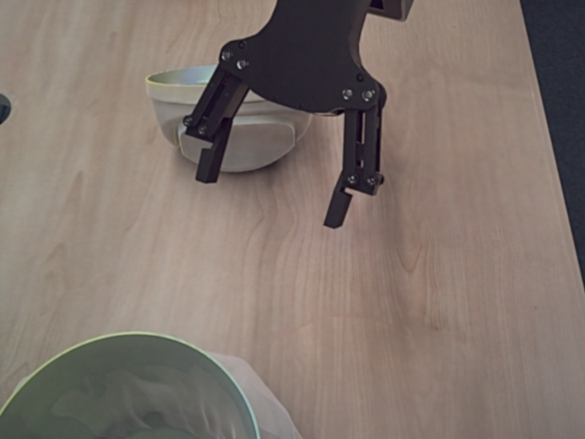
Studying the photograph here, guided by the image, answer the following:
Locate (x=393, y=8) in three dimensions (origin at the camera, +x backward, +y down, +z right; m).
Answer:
(-0.438, -0.145, 0.069)

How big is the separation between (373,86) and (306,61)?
0.124 ft

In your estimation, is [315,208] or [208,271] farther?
[315,208]

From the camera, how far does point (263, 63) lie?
0.335 metres

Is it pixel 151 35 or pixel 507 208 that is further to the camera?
pixel 151 35

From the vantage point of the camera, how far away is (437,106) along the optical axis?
23.45 inches

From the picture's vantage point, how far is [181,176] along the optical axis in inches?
21.48

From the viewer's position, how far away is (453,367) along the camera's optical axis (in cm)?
45.9

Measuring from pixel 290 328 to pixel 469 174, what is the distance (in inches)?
8.37

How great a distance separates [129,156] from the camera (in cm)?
55.6

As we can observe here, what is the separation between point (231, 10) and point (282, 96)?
1.205 feet

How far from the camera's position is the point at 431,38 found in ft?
2.119

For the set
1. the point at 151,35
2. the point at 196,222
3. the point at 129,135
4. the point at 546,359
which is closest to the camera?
the point at 546,359

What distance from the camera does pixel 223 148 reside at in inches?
14.33

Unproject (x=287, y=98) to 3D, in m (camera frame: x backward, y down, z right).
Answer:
(-0.332, -0.063, -0.003)

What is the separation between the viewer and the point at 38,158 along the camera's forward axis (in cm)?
55.3

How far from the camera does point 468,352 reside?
18.33 inches

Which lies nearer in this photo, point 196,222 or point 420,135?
point 196,222

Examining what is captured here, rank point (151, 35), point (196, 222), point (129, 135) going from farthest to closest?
point (151, 35)
point (129, 135)
point (196, 222)

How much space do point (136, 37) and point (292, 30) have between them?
1.168 feet

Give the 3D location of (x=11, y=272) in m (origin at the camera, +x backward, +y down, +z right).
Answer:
(-0.492, 0.041, -0.217)

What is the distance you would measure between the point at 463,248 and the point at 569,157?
0.931 meters

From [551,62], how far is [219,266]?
1.239m
